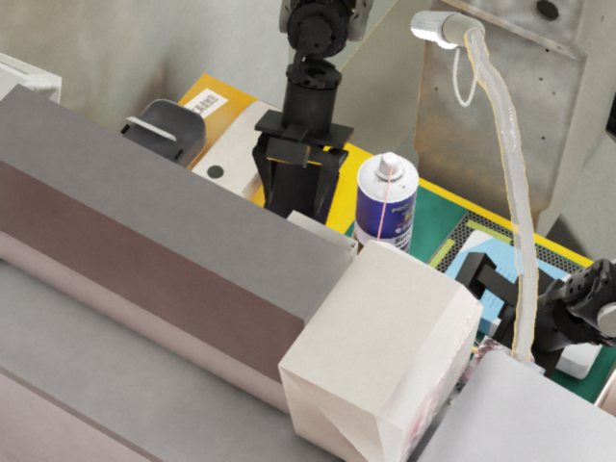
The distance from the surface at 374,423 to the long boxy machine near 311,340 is 0.076 meters.
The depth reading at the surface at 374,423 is 1.059 meters.
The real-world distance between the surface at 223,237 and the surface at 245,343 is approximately 0.091 meters.
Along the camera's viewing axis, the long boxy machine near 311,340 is 1.075 meters out.
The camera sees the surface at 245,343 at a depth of 1.156 meters.
